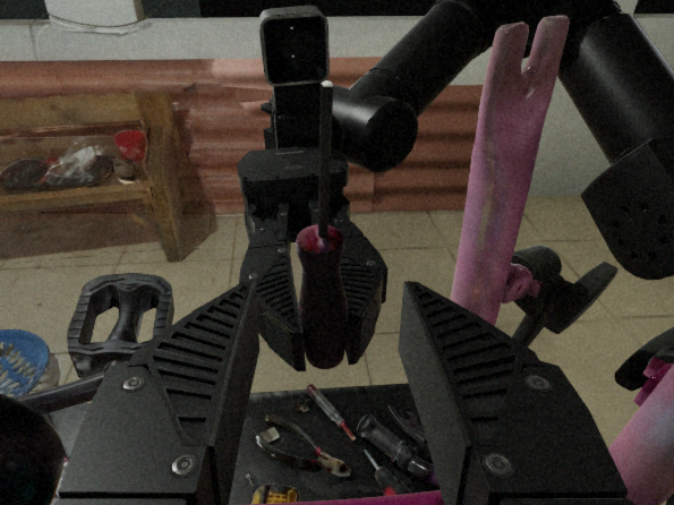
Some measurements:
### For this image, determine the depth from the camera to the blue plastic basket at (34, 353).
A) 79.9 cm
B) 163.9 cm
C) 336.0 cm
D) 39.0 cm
B)

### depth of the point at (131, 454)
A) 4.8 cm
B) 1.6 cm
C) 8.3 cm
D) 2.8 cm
C)

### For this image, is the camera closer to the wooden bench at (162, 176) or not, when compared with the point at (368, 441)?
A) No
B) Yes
A)

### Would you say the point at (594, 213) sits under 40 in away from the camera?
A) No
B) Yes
B)

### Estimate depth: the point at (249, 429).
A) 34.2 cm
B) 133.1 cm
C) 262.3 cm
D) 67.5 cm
D)

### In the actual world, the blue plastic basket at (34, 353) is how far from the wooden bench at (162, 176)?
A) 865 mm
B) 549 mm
A)

